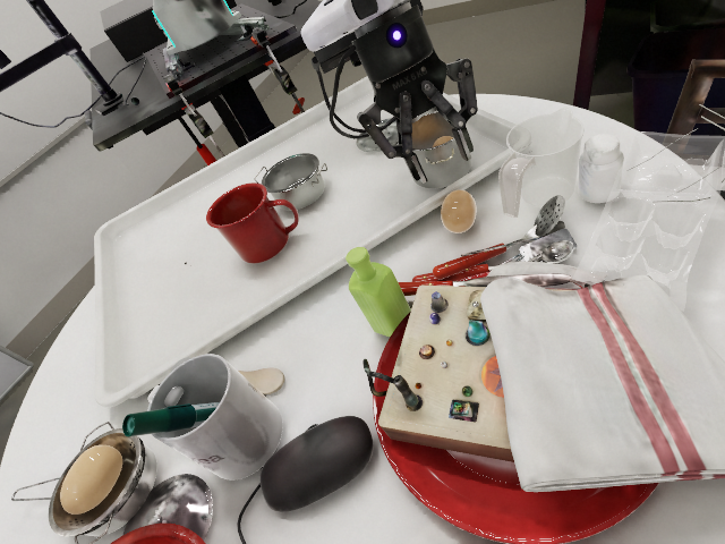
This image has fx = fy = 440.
Operator: Would you say the black computer mouse at 351,445 sits under 79 cm away from the camera?
(a) Yes
(b) No
Robot: a
Operator: What's the distance from my viewpoint to the ladle at 552,252?
(a) 165.4 cm
(b) 108.6 cm
(c) 71.3 cm
(d) 46.9 cm
Robot: d
Operator: Please tell me the depth of the spot at pixel 112,292 as seen from the camera.
(a) 70.5 cm
(b) 124.0 cm
(c) 40.1 cm
Robot: a
Operator: depth from camera for the spot at pixel 171,262
(a) 104.7 cm
(b) 72.6 cm
Robot: b
Operator: If I drew a straight line from the ladle at 552,252 to the black computer mouse at 351,445, how long would it be?
(a) 12.2 cm
(b) 29.1 cm
(c) 7.9 cm
(d) 18.8 cm
Robot: b
Operator: Distance of the clear measuring cup at 528,171 from the lens?
(a) 49.0 cm
(b) 84.9 cm
Robot: a
Operator: Please compute the straight-line distance between the clear measuring cup at 528,171 and the white towel at 634,396.
(a) 120.9 cm
(b) 58.5 cm
(c) 28.3 cm
(d) 13.7 cm
Robot: c
Operator: So how far is the egg at 452,206 from the spot at pixel 16,70?
(a) 51.0 cm
(b) 92.3 cm
Robot: b
